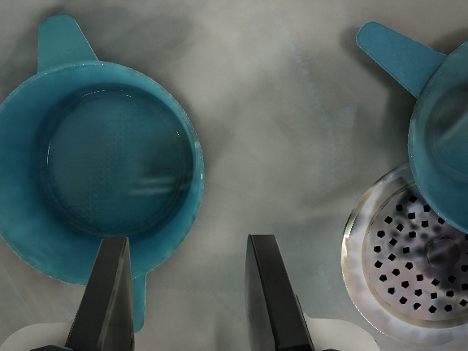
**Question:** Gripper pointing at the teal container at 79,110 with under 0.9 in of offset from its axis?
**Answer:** no

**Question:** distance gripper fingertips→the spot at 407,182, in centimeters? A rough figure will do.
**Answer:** I'd put it at 17 cm.

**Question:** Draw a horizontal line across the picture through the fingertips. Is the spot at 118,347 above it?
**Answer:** No.

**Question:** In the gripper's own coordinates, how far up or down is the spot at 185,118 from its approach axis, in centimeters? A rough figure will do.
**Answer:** Move 2 cm up.

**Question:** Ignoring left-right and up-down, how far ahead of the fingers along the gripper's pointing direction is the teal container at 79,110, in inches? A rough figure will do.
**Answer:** About 5 in, forward only.

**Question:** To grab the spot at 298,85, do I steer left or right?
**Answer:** Right, as far as I can tell.

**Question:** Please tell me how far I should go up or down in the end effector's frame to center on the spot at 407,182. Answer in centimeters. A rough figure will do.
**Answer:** It's 3 cm down in the gripper's frame.

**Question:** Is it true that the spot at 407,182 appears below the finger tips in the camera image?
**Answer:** No.

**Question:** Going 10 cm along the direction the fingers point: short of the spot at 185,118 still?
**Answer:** no

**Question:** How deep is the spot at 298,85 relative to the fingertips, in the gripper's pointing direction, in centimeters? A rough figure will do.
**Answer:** 13 cm more.

